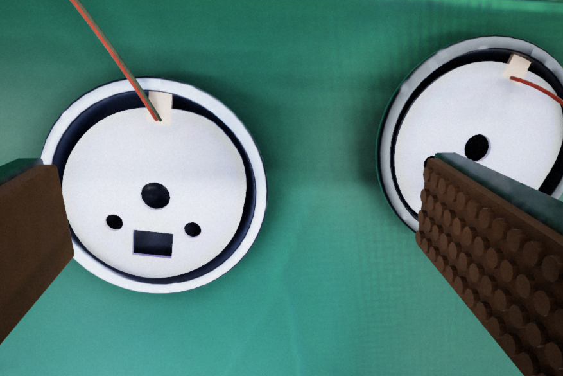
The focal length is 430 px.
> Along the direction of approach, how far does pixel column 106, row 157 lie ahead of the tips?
Roughly 3.1 centimeters ahead of the tips.
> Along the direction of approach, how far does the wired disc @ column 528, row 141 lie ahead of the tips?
Roughly 3.2 centimeters ahead of the tips.
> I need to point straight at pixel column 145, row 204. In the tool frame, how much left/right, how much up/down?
It's 3.3 centimeters to the left and 1.4 centimeters down in the gripper's frame.
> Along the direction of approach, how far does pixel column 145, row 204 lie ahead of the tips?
Roughly 3.1 centimeters ahead of the tips.
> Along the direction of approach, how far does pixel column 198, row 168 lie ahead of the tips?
Roughly 3.1 centimeters ahead of the tips.
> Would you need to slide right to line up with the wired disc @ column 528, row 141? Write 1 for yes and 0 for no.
1
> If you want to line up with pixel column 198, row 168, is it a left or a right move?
Left for pixel column 198, row 168.
